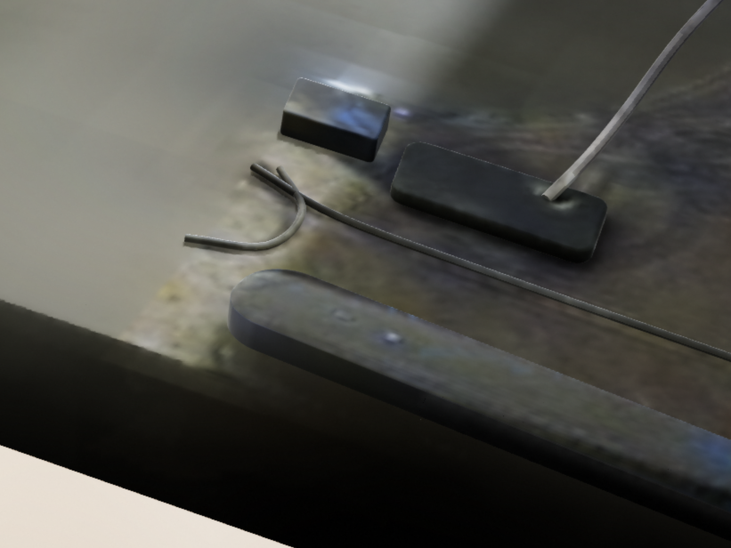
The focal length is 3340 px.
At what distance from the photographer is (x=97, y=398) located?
6.660 ft

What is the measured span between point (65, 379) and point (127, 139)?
0.298 metres

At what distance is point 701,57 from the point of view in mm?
2519

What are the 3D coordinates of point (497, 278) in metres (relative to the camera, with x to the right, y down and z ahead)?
(0.087, 0.003, 2.206)

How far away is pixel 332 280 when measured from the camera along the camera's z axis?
2181 mm

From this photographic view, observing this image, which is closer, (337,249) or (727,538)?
(727,538)

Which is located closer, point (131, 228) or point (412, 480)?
point (412, 480)

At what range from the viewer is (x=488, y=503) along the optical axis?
1.997m

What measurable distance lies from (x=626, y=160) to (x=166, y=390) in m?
0.470

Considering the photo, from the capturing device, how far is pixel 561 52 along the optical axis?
2.493m

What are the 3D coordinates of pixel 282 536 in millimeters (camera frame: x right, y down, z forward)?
(-48, 153, 1940)

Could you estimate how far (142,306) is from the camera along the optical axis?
2.123 meters

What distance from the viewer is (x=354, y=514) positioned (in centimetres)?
196.8

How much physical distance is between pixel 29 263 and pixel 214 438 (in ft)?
0.690

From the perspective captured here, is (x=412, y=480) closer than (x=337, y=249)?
Yes

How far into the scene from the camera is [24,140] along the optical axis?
2.275m

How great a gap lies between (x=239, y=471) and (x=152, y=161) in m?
0.353
